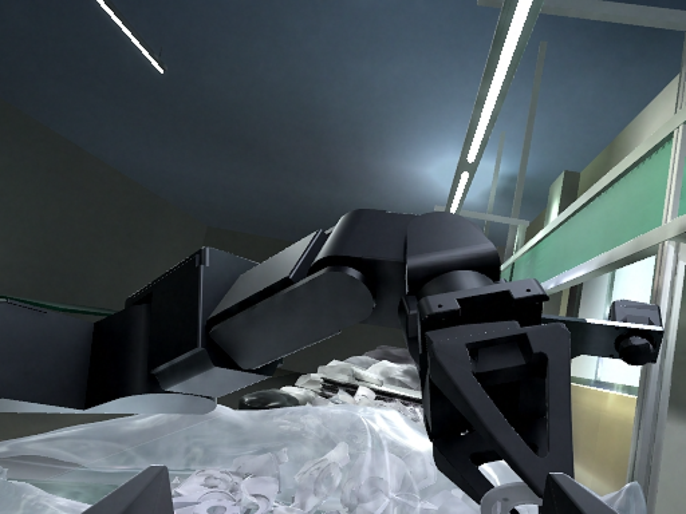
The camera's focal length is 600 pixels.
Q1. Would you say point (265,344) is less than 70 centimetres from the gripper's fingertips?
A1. Yes

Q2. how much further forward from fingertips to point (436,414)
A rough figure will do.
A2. 18 centimetres

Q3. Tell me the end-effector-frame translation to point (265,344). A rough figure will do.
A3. 7 centimetres left, 15 centimetres down, 31 centimetres forward

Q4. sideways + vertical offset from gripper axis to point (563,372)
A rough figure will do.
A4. 9 centimetres right, 7 centimetres down

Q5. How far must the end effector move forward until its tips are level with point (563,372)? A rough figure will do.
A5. 15 centimetres

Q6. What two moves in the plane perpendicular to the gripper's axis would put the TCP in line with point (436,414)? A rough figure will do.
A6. 4 centimetres right, 12 centimetres down

